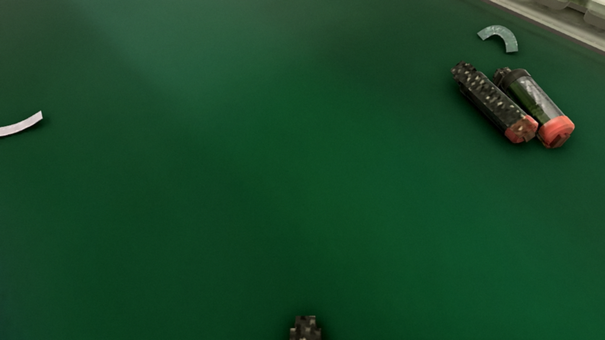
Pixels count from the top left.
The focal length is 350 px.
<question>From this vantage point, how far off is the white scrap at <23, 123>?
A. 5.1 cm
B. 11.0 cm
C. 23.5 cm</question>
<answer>C</answer>
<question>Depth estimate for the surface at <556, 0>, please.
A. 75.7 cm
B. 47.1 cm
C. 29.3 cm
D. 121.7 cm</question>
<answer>C</answer>
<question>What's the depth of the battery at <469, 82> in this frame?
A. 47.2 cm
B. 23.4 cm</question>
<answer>B</answer>
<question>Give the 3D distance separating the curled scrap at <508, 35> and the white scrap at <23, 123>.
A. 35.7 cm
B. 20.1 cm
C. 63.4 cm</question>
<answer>A</answer>
